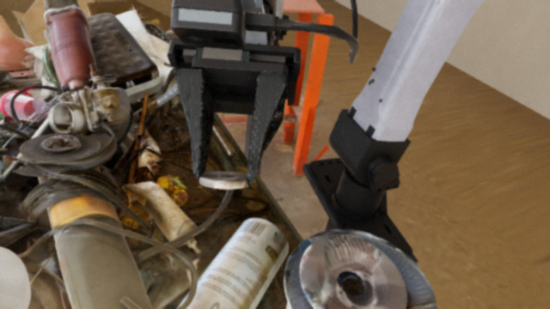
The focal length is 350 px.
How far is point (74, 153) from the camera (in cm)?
42.7
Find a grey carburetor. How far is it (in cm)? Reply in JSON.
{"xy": [76, 120], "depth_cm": 46.6}
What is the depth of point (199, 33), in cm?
20.8
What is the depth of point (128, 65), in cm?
62.3
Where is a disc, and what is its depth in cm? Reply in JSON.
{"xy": [381, 287], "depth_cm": 26.3}
